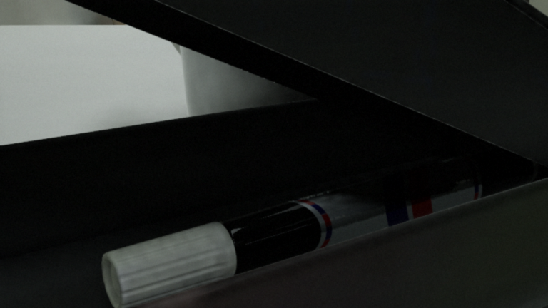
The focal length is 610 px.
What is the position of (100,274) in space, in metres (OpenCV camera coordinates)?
(-0.045, 0.031, 0.157)

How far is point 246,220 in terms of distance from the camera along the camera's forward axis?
148 mm

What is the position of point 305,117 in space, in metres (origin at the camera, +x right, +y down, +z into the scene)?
(0.011, -0.013, 0.209)

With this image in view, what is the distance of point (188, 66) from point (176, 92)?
0.463ft

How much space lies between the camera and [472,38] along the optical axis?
4.45 inches

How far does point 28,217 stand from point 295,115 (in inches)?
3.54

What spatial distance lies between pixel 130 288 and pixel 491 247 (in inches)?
2.99

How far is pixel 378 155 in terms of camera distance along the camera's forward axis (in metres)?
0.233

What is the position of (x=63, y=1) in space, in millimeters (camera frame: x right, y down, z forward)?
(-646, -468, 1866)

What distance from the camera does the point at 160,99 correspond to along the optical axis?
14.32 inches

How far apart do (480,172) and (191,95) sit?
11.9cm

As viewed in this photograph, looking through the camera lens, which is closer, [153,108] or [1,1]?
[153,108]

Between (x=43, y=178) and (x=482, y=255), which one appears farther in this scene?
(x=43, y=178)

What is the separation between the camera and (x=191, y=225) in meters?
0.186

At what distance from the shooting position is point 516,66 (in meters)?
0.122

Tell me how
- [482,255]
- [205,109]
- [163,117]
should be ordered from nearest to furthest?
[482,255], [205,109], [163,117]

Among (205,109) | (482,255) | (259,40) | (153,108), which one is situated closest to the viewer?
(259,40)

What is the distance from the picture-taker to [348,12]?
9.6cm

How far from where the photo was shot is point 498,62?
0.390 feet

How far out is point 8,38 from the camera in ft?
2.191

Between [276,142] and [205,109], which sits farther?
[205,109]

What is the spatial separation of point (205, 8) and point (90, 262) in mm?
102

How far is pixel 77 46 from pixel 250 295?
55.1 cm
